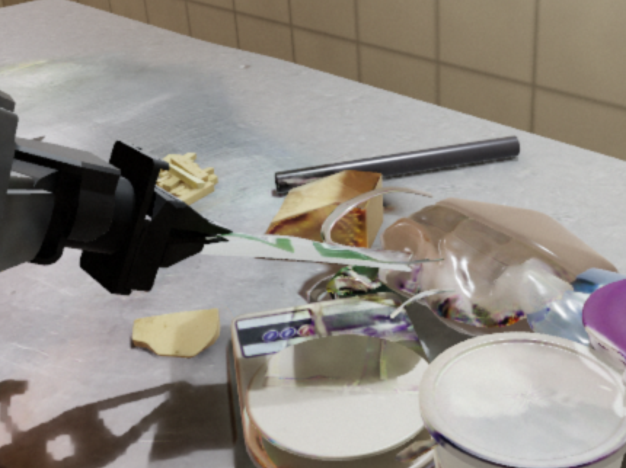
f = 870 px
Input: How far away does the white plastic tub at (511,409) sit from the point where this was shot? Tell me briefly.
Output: Looks like 48.1 cm.
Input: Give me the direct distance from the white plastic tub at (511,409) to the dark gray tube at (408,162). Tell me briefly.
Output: Straight line: 58.6 cm.
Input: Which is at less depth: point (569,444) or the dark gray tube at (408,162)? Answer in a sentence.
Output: It looks like point (569,444) is nearer.
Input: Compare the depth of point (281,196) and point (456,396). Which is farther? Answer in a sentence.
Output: Point (281,196), it's more distant.
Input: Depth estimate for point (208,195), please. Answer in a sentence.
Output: I'd say 104.0 cm.
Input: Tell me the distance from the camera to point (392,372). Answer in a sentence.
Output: That's 64.8 cm.
